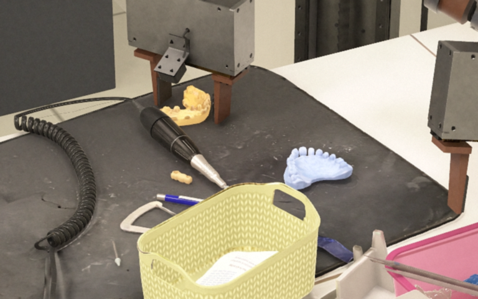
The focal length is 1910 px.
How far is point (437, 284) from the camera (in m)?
1.824
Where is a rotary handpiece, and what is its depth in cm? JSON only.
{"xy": [179, 144], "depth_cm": 210.0}
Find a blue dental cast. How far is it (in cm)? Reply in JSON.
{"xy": [320, 166], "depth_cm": 208.4}
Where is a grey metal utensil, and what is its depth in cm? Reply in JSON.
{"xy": [468, 292], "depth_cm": 183.9}
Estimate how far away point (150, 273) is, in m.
1.814
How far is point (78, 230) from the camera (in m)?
1.979
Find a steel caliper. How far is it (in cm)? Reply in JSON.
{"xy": [128, 223], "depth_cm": 200.1}
